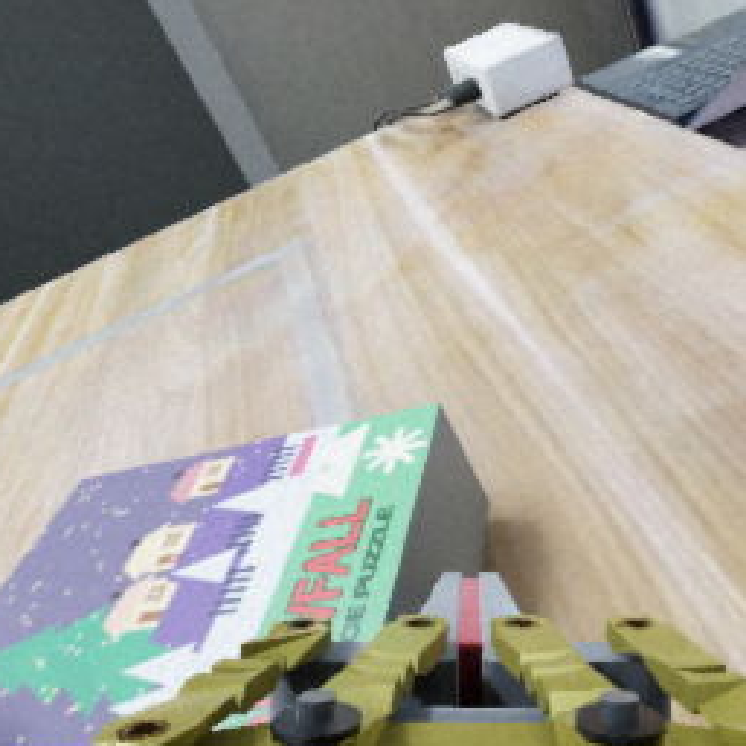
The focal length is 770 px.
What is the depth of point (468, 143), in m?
0.636
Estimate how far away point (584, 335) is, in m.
0.347
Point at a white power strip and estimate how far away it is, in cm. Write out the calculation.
Location: (532, 56)
Endpoints: (477, 84), (562, 46)
Size in pixels = sqrt((562 - 477)**2 + (84 - 46)**2) = 93 px
Physical size ~ 7.7 cm
Depth = focal length * physical size / size in pixels = 770 * 7.7 / 93 = 63.8 cm
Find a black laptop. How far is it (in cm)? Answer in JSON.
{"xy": [677, 85], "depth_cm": 67.3}
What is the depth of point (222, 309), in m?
0.534
